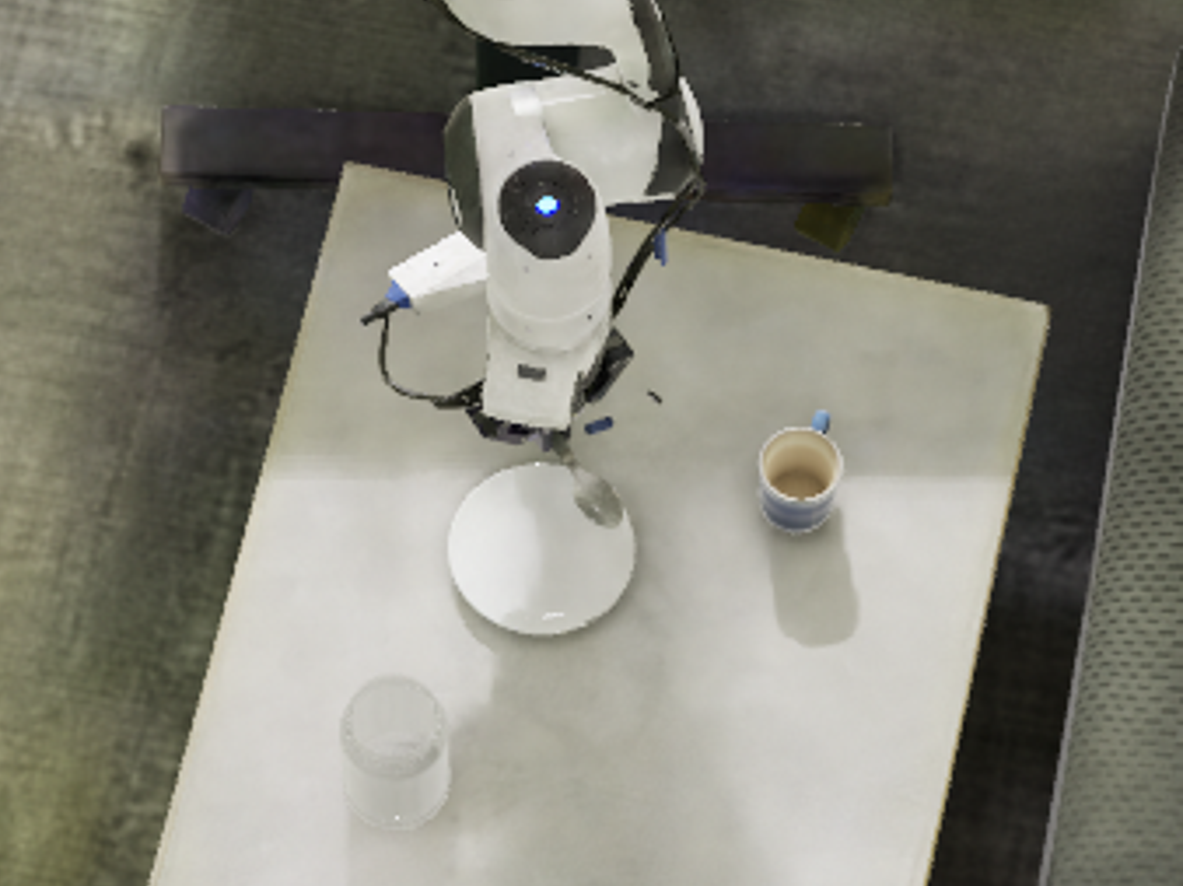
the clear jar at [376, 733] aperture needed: 0.08 m
